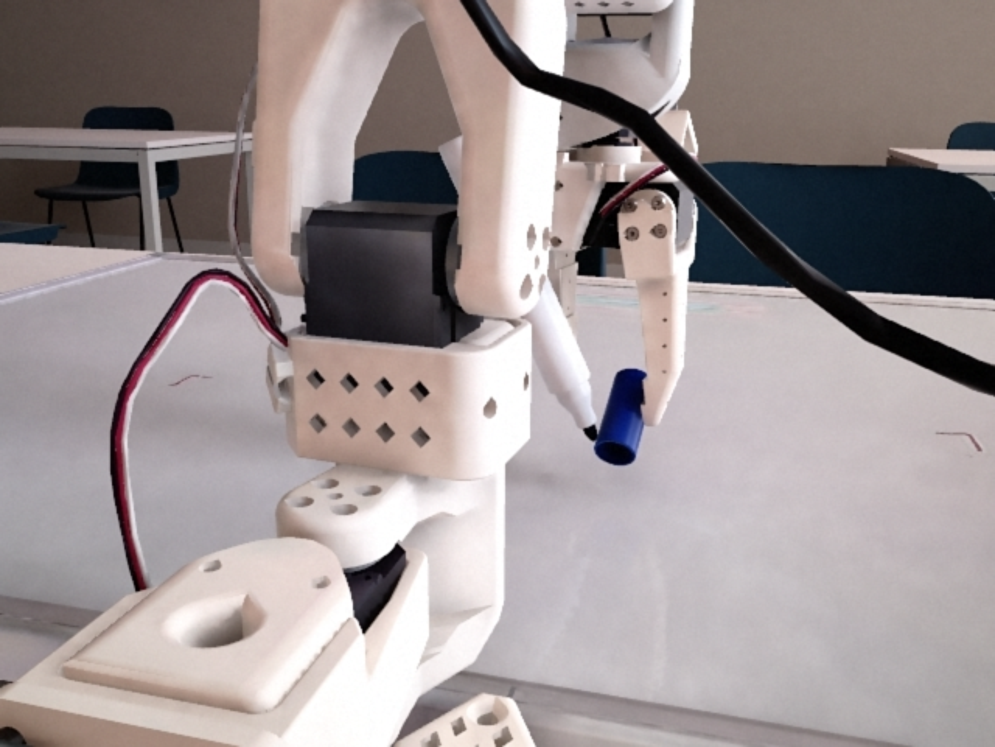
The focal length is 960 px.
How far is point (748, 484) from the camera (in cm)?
38.8
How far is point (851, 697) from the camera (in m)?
0.25
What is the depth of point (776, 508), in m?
0.37
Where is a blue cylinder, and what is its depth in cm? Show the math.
Pixel: (622, 424)
Endpoints: (611, 463), (637, 369)
Span in pixels = √((637 - 611)² + (463 - 369)²) = 98 px
Physical span ≈ 4.0 cm
Distance = focal length · physical span / span in pixels = 960 · 4.0 / 98 = 39.2 cm
